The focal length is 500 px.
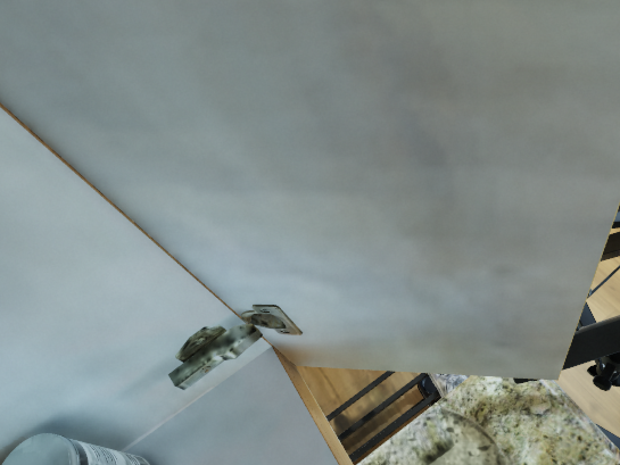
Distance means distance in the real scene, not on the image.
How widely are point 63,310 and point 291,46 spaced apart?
0.231 m

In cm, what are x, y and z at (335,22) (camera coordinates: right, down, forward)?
(0.8, -6.6, 15.4)

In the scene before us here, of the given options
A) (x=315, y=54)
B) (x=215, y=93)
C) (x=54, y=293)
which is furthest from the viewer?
(x=54, y=293)

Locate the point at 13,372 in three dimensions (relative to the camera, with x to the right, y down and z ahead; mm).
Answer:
(-182, 86, 327)

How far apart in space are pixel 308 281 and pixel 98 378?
0.561ft

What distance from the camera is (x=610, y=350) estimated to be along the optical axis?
1.695ft

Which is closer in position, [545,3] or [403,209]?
[545,3]

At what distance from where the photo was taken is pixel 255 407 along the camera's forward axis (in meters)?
0.441

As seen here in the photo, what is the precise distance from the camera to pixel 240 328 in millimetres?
403

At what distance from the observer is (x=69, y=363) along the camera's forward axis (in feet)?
1.139

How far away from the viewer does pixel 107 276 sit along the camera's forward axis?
12.28 inches

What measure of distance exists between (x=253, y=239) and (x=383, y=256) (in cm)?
7.6

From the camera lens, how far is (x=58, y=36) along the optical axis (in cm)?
18.1

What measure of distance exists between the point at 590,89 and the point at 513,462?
93.4cm

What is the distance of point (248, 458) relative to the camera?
420mm

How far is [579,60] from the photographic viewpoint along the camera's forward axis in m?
0.149

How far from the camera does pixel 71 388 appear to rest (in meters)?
0.365

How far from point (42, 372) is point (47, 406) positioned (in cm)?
4.0

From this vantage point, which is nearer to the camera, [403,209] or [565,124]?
[565,124]

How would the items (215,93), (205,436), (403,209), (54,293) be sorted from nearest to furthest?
1. (215,93)
2. (403,209)
3. (54,293)
4. (205,436)

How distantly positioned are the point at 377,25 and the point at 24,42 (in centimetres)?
12.8

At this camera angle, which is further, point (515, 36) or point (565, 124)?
point (565, 124)

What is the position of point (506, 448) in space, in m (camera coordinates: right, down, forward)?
(0.373, 0.408, 0.924)
